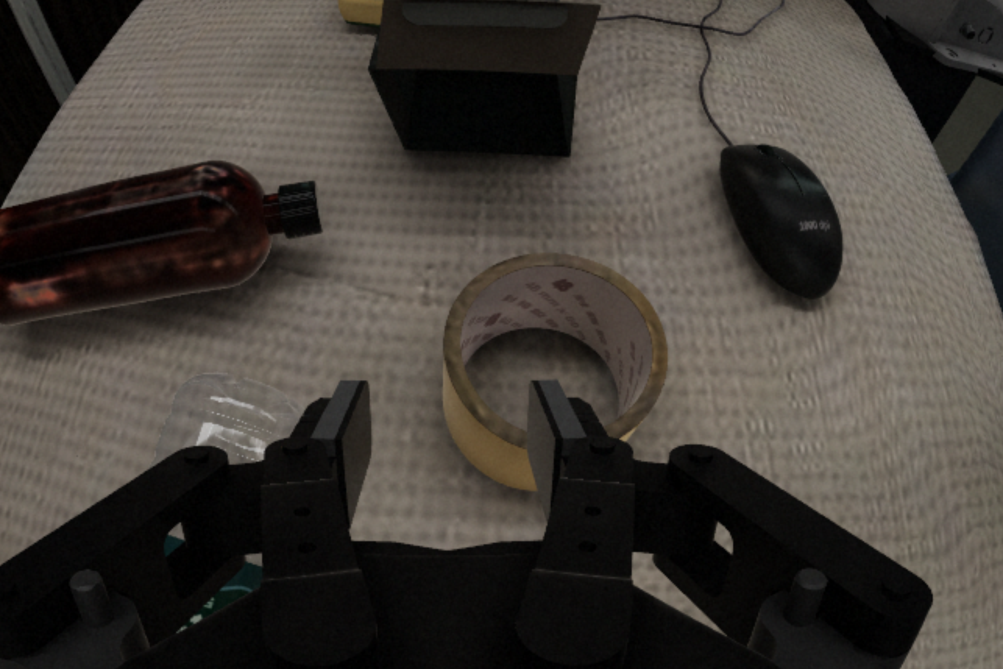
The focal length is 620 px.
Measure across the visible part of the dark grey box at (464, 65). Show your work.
Physical size ~ 10.9 cm
Opposite edges: (369, 62), (578, 70)
Apparent size = sqrt((578 - 369)**2 + (70 - 62)**2) = 209 px
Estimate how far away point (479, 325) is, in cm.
27.5
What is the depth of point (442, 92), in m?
0.40
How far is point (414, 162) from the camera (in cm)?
36.7
